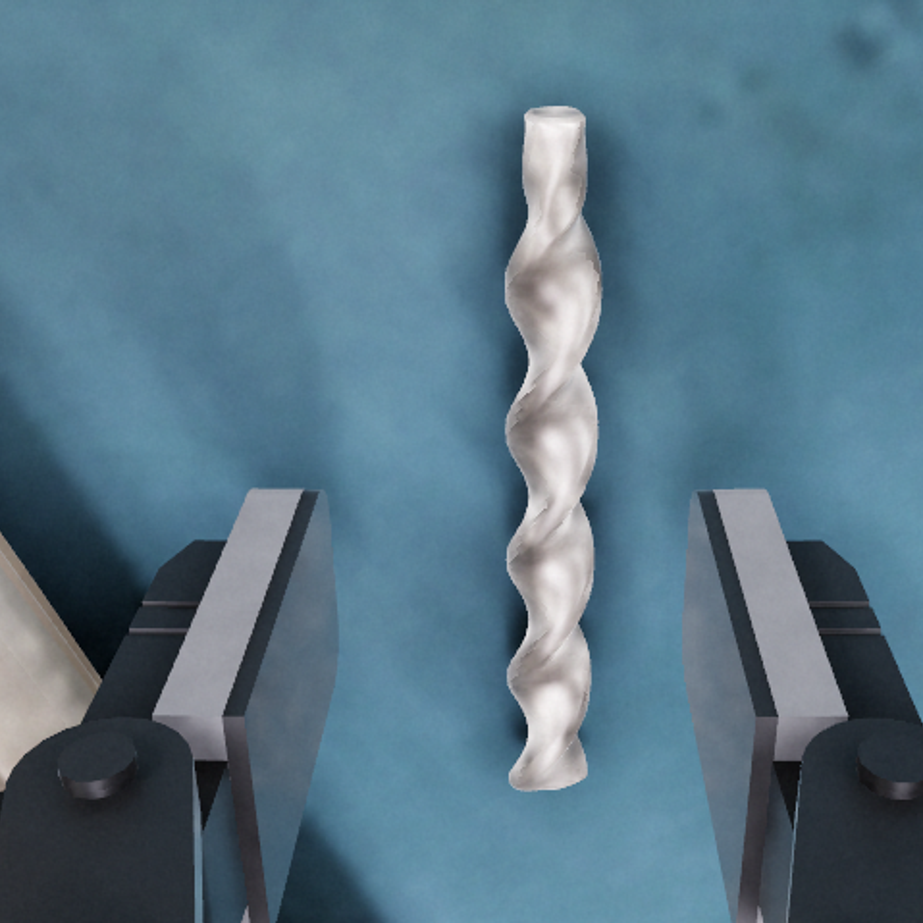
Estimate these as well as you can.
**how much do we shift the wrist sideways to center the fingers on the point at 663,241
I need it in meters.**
right by 0.015 m

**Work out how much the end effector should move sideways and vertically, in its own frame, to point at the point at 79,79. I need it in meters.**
left by 0.040 m; up by 0.045 m

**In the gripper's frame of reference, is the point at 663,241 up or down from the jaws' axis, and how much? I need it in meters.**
up by 0.029 m

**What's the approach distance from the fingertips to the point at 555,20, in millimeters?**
20 mm

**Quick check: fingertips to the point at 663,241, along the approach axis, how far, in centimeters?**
2.0 cm

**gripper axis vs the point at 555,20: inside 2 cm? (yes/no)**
no

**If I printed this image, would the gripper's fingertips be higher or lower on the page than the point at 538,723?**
higher

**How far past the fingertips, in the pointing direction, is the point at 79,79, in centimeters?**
2.0 cm

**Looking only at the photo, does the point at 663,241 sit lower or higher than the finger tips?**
higher

